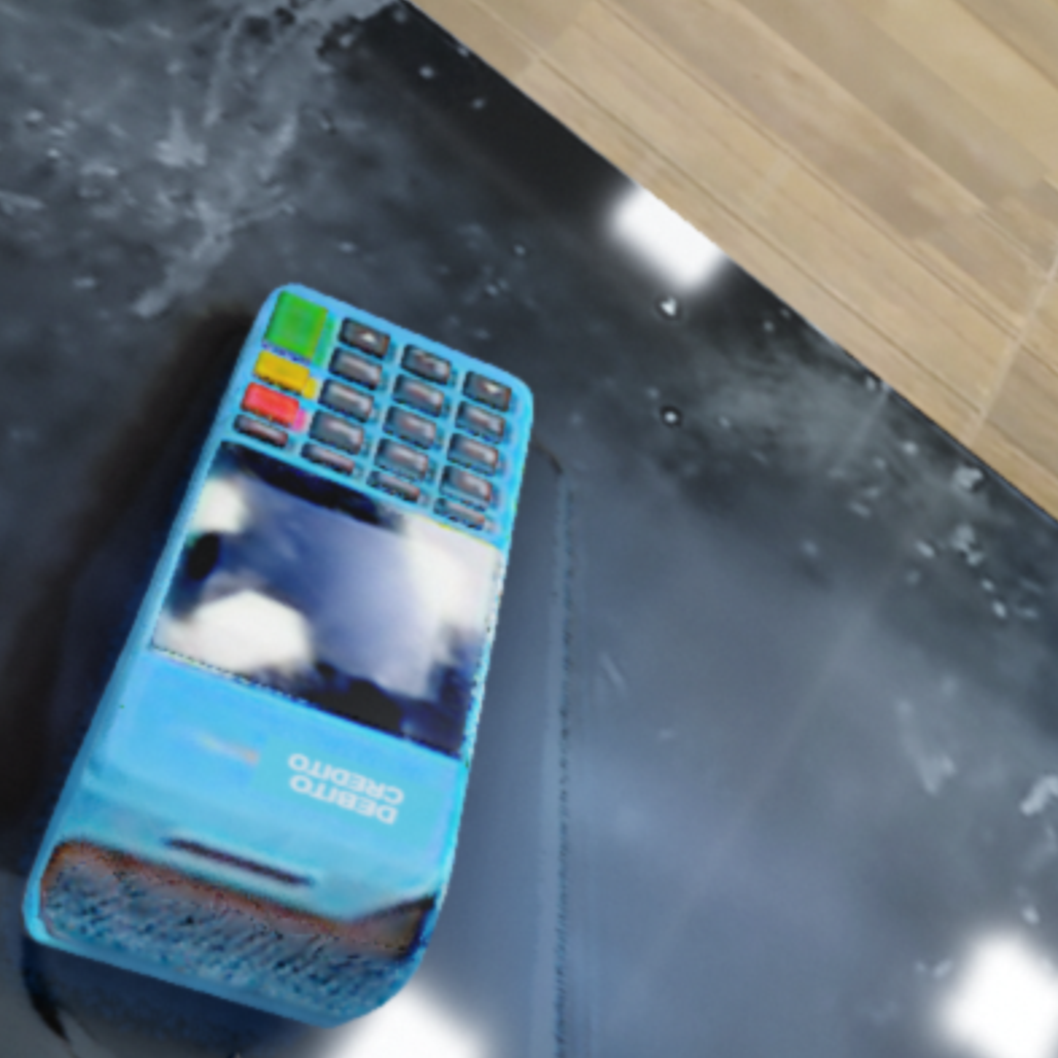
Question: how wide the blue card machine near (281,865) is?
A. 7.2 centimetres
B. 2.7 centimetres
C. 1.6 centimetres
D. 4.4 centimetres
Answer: A.

